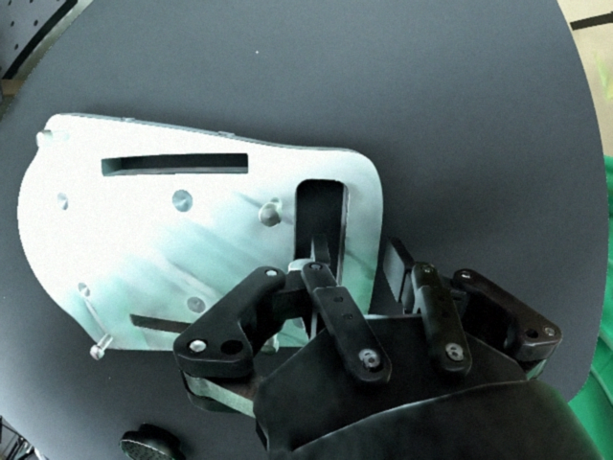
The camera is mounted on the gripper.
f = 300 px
What is the depth value of the white board seen at x=143, y=240? Tell me briefly.
16.4 cm or so.
Point x=137, y=162: less than 36 cm from camera? (yes/no)
yes
i need the depth for point x=556, y=159
Tell me briefly.
Somewhere near 16.4 cm.
does point x=265, y=237 exceed 7 cm in distance from the camera
(yes/no)
yes
